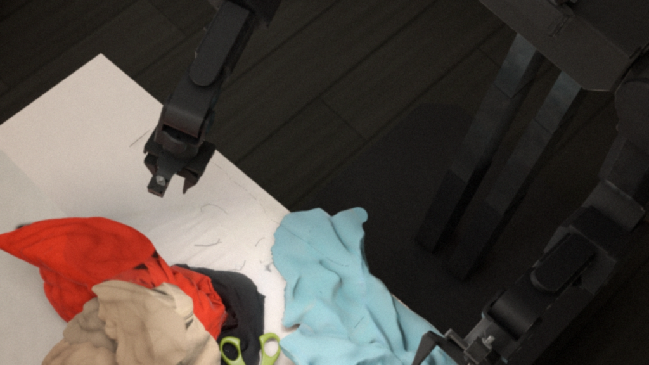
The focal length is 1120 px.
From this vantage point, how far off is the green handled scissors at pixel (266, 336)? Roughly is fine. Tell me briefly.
Roughly 1.9 m from the viewpoint.
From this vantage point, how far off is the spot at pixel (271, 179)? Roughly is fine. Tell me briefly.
Roughly 2.8 m from the viewpoint.
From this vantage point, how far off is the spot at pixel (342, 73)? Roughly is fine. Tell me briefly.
Roughly 3.0 m from the viewpoint.
